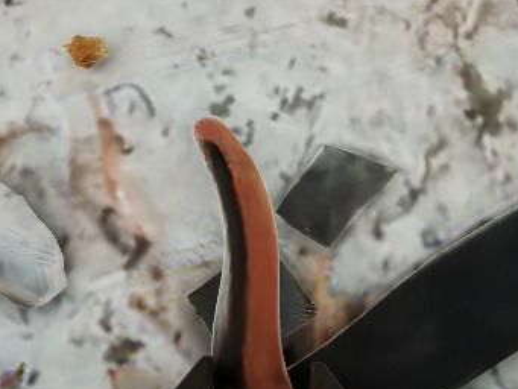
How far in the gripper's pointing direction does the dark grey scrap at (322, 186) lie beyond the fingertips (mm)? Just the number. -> 65
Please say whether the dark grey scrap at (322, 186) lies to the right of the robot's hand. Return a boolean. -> true
